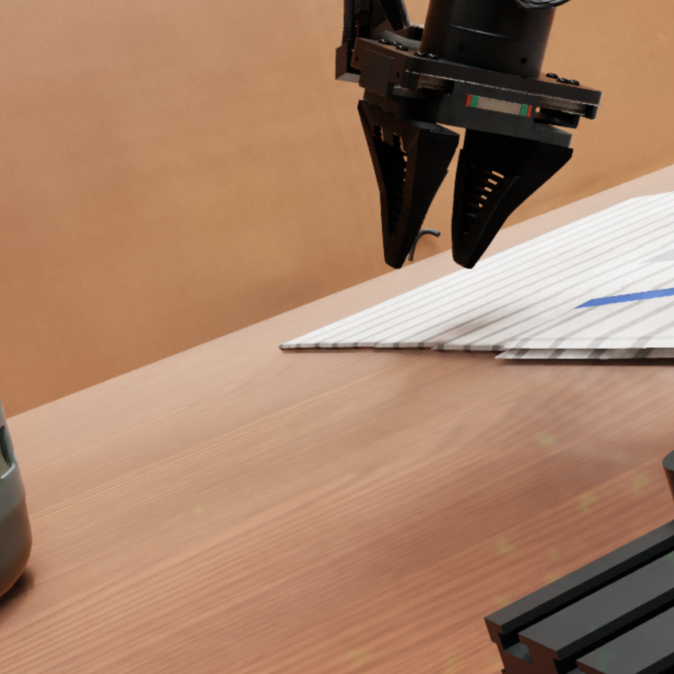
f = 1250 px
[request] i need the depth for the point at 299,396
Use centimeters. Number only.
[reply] 63.6
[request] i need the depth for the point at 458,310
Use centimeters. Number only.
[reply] 70.3
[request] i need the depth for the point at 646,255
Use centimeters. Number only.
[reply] 67.8
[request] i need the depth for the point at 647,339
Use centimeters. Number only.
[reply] 47.1
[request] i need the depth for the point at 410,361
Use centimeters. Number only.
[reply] 63.1
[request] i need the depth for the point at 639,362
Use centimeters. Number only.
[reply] 47.7
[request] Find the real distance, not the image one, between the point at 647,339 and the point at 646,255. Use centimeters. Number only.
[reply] 21.8
